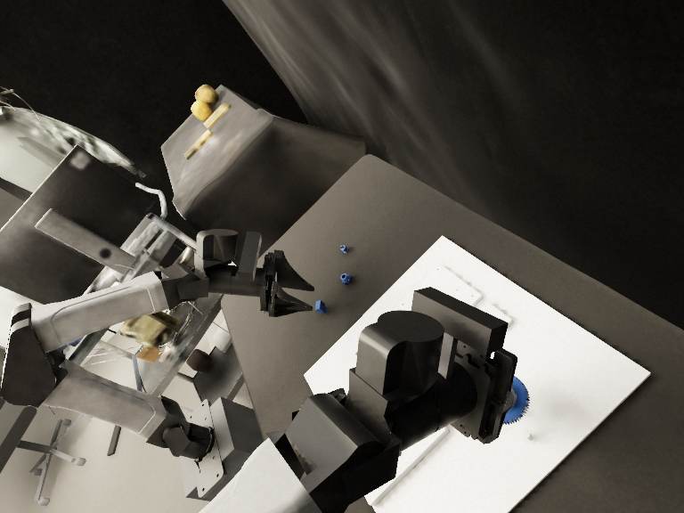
the surface at (35, 249) → the surface at (205, 263) length = 105 cm.
the surface at (451, 395) distance from lens = 36 cm.
deeper object, the surface at (205, 263) vs the surface at (63, 206) = The surface at (63, 206).
range the surface at (63, 206) to the surface at (59, 280) = 27 cm.
lens-to-surface at (444, 356) distance = 37 cm.
farther one between the surface at (466, 482) and the surface at (59, 280) = The surface at (59, 280).
